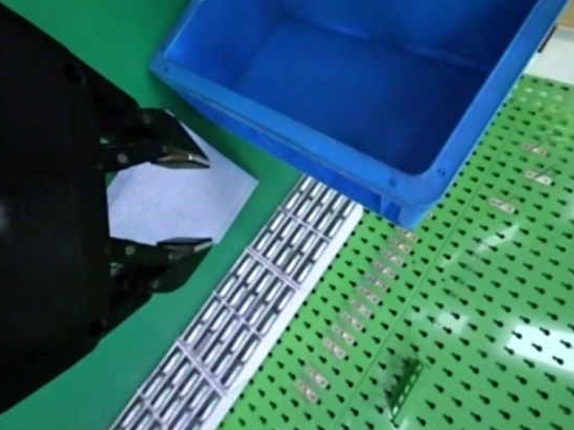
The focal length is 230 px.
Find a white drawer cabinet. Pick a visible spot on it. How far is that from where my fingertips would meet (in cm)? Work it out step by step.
Where the fingertips would meet: at (192, 203), depth ≈ 15.8 cm
White drawer cabinet: at (308, 253), depth ≈ 68.5 cm
Forward = object depth - fingertip depth = 68.5 - 15.8 = 52.7 cm
Right of the fingertips ≈ 7.4 cm
Down from the fingertips ≈ 10.9 cm
Total distance = √(forward² + right² + down²) = √(52.7² + 7.4² + 10.9²) = 54.3 cm
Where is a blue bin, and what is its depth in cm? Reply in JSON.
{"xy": [432, 48], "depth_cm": 28.2}
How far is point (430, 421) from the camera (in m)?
0.624
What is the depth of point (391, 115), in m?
0.293
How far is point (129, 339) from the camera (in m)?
0.527
